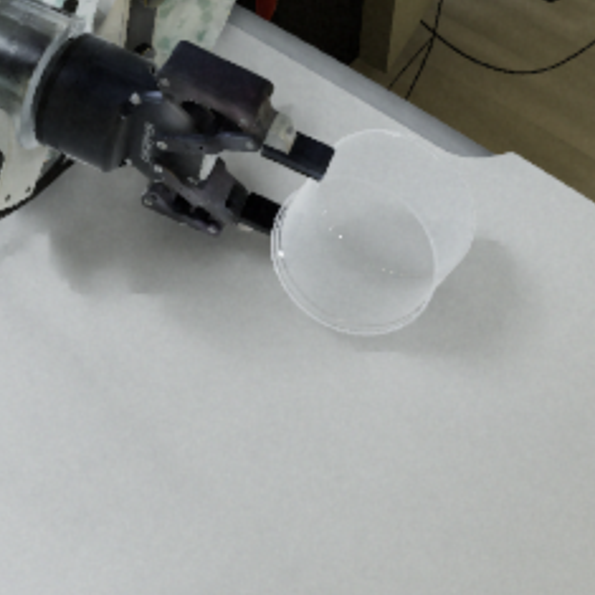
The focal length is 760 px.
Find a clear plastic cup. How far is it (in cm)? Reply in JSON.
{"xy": [408, 226], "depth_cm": 42.5}
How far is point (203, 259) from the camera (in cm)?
50.5
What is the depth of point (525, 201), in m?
0.553
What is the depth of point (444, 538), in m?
0.413
